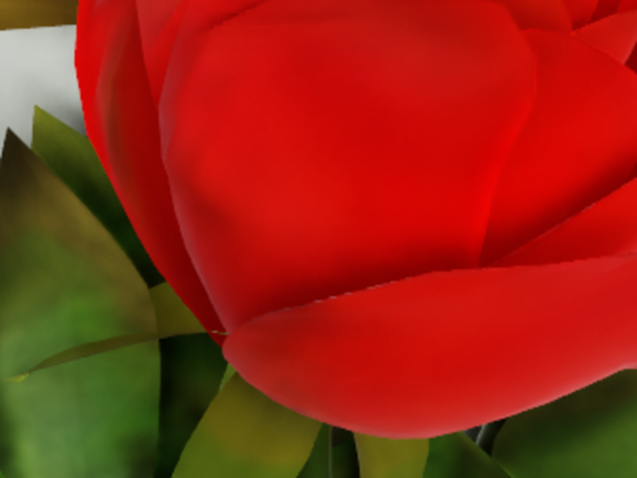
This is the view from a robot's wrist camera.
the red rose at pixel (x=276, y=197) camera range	9 centimetres
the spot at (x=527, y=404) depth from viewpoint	11 centimetres
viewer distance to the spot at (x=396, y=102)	9 centimetres
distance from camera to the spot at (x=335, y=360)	10 centimetres
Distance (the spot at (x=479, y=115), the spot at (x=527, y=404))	4 centimetres
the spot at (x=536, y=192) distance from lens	10 centimetres
